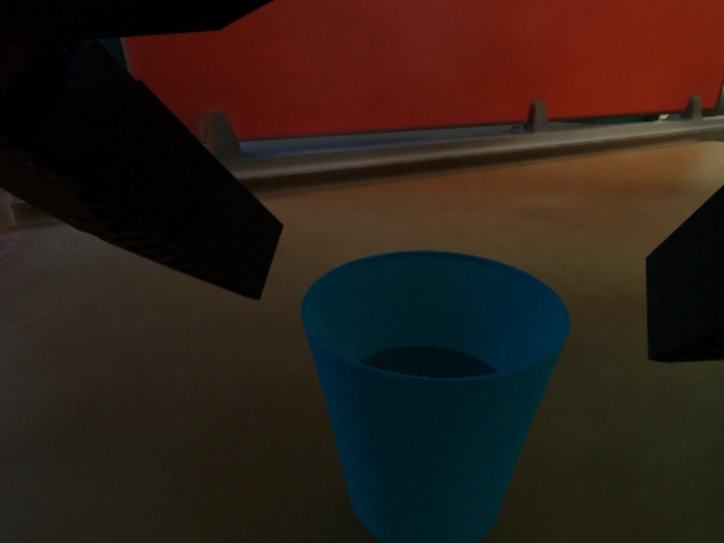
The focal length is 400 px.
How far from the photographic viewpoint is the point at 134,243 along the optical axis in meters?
0.101

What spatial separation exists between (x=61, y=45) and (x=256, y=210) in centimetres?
6.0

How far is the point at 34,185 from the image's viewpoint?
0.079 m

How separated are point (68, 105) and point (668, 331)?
125 mm

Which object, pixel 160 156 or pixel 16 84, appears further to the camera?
pixel 160 156

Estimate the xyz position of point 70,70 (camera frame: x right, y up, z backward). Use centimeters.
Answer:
(-5.0, 3.5, -7.0)

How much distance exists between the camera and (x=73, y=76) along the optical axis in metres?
0.069

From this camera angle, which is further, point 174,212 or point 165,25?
point 174,212

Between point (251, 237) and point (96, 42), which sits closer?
point (96, 42)

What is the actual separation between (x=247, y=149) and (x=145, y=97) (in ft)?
3.185

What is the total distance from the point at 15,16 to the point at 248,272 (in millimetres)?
108

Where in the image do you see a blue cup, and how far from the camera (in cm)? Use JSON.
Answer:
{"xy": [403, 334], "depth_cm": 16.6}

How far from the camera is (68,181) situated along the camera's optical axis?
0.073m

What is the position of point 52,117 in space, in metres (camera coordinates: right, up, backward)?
(-0.051, 0.026, -0.067)

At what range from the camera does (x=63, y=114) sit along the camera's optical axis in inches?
2.71

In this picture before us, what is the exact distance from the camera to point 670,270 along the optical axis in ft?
0.292

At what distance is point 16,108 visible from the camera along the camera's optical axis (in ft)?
0.209

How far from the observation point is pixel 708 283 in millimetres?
73
